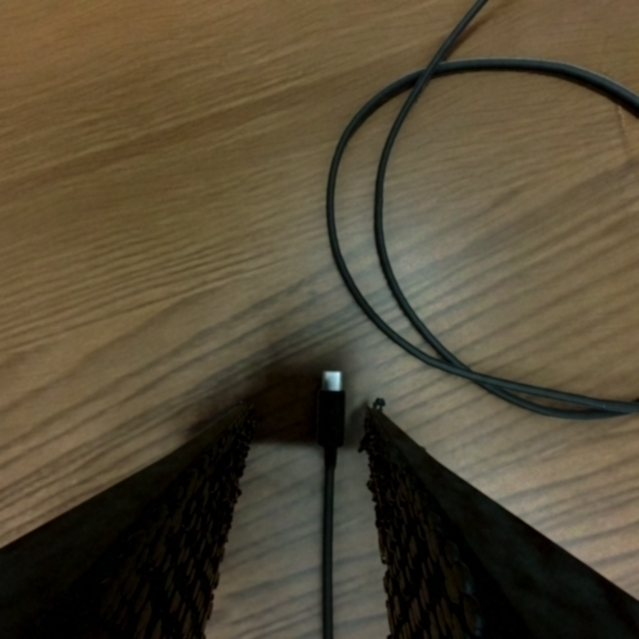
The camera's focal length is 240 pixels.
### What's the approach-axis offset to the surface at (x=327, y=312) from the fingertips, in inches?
1.4 in.

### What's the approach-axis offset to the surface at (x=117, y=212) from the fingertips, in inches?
2.4 in.

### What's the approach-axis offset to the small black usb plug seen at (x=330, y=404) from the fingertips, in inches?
0.4 in.

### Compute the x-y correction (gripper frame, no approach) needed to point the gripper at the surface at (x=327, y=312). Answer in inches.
Right by 0.3 in, up by 1.2 in.

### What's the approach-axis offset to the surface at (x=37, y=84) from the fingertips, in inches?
3.8 in.

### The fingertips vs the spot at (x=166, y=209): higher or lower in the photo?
Lower.

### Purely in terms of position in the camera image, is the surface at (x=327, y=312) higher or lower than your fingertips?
Higher.

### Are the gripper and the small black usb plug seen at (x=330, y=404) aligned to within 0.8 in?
Yes.

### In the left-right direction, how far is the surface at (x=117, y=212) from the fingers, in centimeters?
Left by 9.6 cm.

